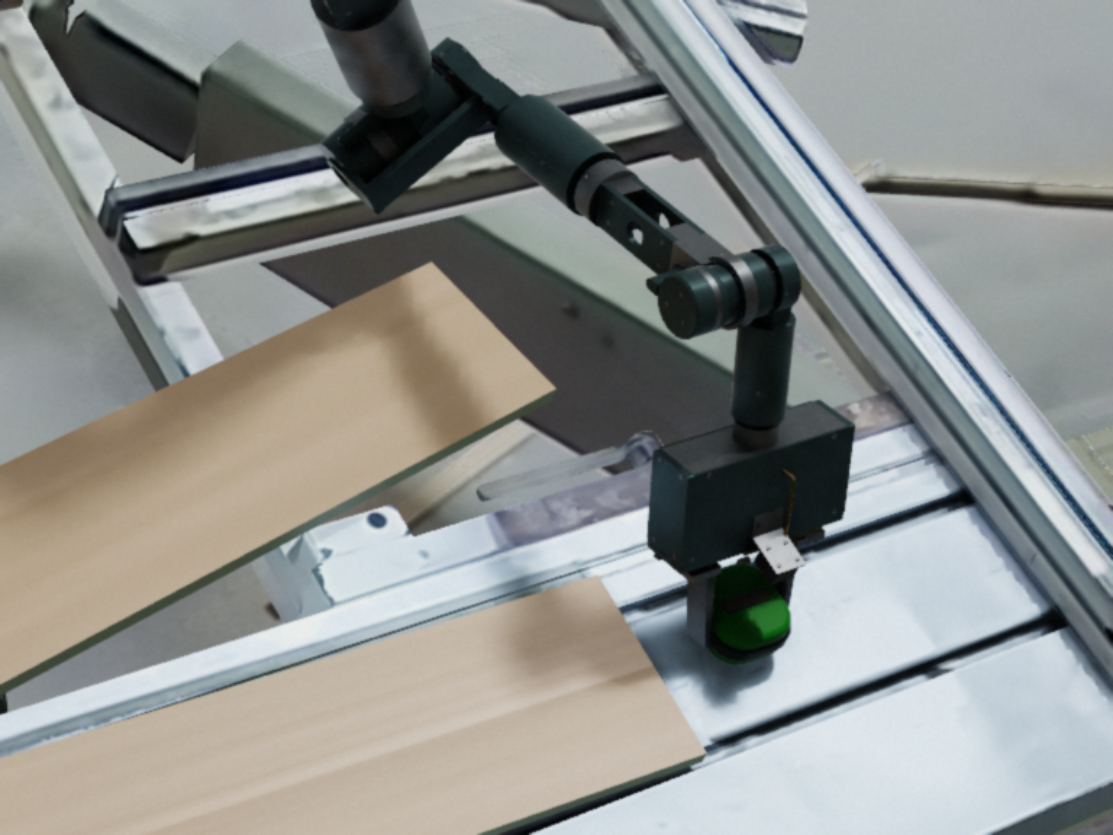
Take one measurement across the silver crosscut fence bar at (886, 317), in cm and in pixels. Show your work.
Actual span ≈ 8.7 cm
Edge pixels: (855, 342), (936, 280)
Apparent span = sqrt((936 - 855)^2 + (342 - 280)^2) = 102 px
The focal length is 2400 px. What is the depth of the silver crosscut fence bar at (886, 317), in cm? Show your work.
Depth = focal length * actual span / apparent span = 2400 * 8.7 / 102 = 204.7 cm
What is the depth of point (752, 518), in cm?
174.0
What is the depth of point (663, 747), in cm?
174.2
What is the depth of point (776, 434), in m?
1.72
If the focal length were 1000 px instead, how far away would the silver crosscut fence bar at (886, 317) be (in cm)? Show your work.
Depth = focal length * actual span / apparent span = 1000 * 8.7 / 102 = 85.3 cm
